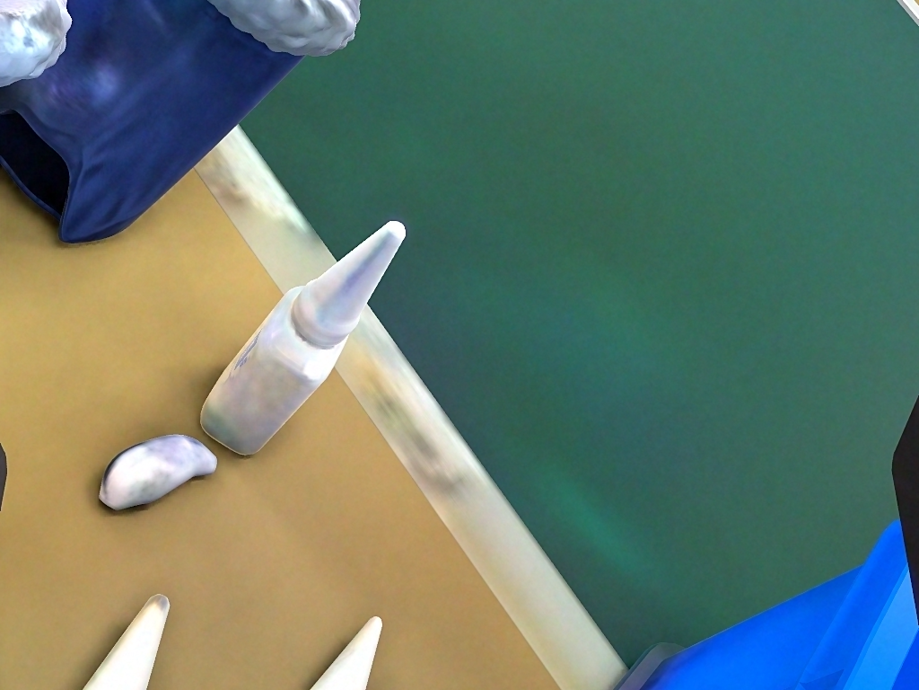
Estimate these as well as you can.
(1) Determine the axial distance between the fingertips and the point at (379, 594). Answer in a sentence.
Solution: Along the tool axis, the point at (379, 594) sits beyond the tool tip by 19.2 cm.
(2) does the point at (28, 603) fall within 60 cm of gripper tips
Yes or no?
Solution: Yes
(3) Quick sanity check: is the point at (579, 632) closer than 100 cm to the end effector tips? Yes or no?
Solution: Yes
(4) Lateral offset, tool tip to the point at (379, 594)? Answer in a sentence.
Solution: Measured sideways from the fingers, the position of the point at (379, 594) is 3.4 cm left.
